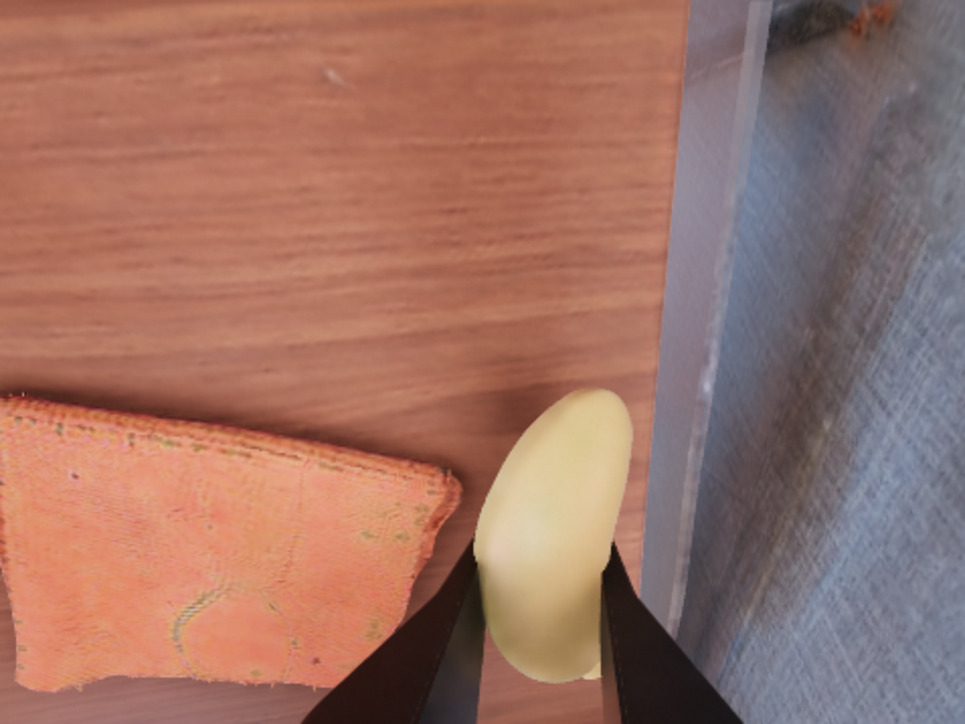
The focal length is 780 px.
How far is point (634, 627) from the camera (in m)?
0.16
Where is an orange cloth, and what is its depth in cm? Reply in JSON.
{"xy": [314, 583], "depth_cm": 23.1}
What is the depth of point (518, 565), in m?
0.17
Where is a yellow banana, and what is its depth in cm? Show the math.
Pixel: (539, 520)
Edge pixels: (477, 522), (612, 540)
Apparent span = sqrt((612 - 477)**2 + (540 - 522)**2) = 136 px
Physical span ~ 3.1 cm
Distance from the camera = focal length * physical span / apparent span = 780 * 3.1 / 136 = 17.8 cm
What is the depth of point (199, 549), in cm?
21.2
